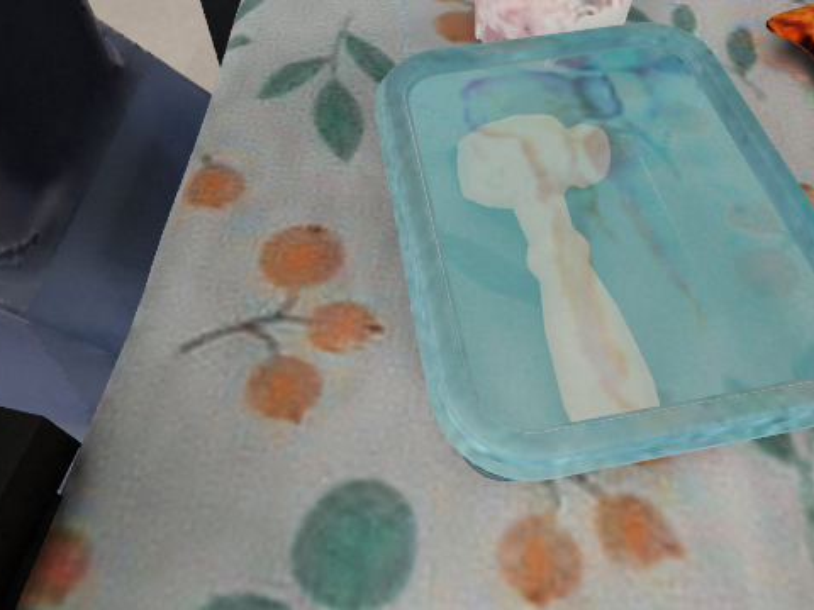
(1) Find the depth of the blue lid. No need to be exact.
Solution: 16cm
(2) Determine whether the blue lid is narrower than 5cm. True or false?
Solution: false
